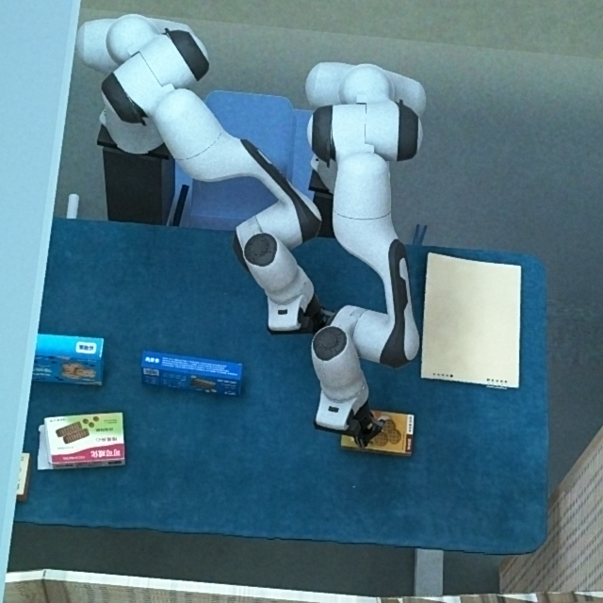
Hey, which is nearer the camera, the surface at (x=253, y=170) or the cream rectangular panel @ (x=464, y=319)? The surface at (x=253, y=170).
Give an estimate of the distance between the dark blue cookie box @ (x=217, y=378) and the light blue cookie box @ (x=64, y=350). 1.1 ft.
From where this photo was taken, how far away is the surface at (x=77, y=380)? 10.8 ft.
In this picture, how far from the camera is the dark blue cookie box @ (x=217, y=378)? 10.6 ft.
Length of the straight line joining the cream rectangular panel @ (x=464, y=319) and the surface at (x=270, y=177)? 2.2 ft.
How far is the surface at (x=106, y=417) from the surface at (x=253, y=170)? 2.1 ft.
How far away from the viewer does the light blue cookie box @ (x=64, y=350) sit? 10.5 ft.
